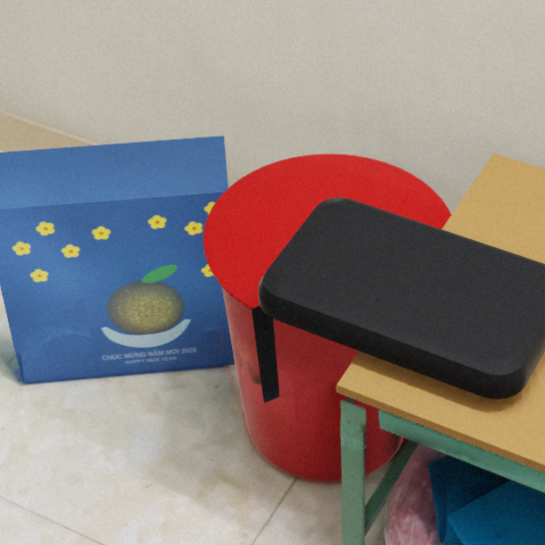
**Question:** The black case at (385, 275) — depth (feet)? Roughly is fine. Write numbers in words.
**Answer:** seven feet

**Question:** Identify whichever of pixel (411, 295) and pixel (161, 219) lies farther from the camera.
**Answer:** pixel (161, 219)

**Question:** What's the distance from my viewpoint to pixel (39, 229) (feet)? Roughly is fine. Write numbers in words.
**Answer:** eight feet

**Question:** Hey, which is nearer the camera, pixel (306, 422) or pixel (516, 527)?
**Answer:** pixel (516, 527)

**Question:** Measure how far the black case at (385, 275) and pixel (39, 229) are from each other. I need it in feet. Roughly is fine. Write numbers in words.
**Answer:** two feet

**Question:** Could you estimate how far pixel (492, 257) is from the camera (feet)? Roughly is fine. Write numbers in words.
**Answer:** seven feet

